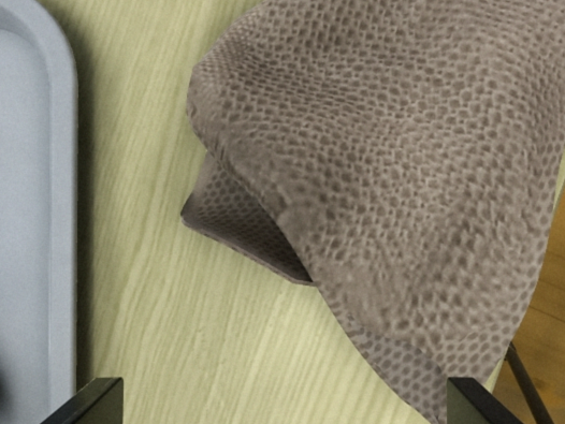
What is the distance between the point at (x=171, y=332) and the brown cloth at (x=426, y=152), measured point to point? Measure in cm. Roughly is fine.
approx. 15 centimeters

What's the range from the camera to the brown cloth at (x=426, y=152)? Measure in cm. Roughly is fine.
approx. 18 centimeters

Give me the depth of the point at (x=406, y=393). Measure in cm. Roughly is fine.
approx. 19 centimeters

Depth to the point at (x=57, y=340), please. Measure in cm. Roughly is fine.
approx. 22 centimeters

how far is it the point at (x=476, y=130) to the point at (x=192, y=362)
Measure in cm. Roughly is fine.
approx. 17 centimeters

